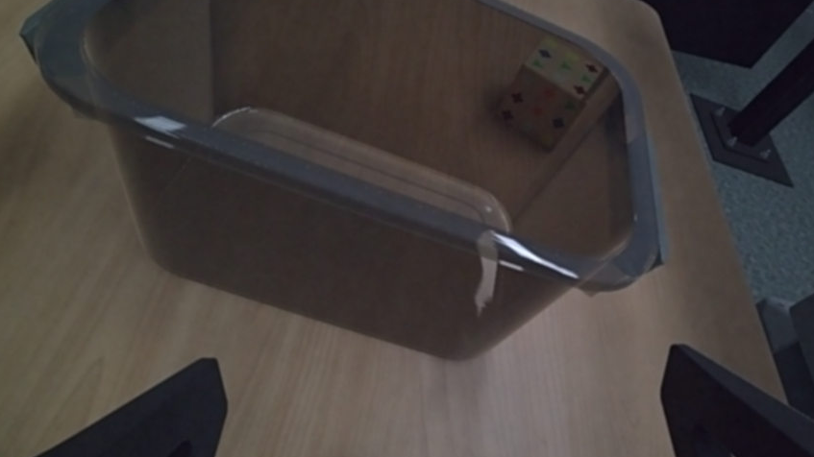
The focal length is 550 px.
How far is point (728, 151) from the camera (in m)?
1.73
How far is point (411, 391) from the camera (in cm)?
28.1
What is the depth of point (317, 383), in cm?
26.7
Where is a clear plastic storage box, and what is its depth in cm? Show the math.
Position in the image: (397, 206)
Endpoints: (39, 9), (650, 270)
Size in the image = sqrt((650 - 39)^2 + (270 - 9)^2) = 664 px
Actual size: about 23.3 cm
Depth = focal length * actual size / size in the image = 550 * 23.3 / 664 = 19.3 cm
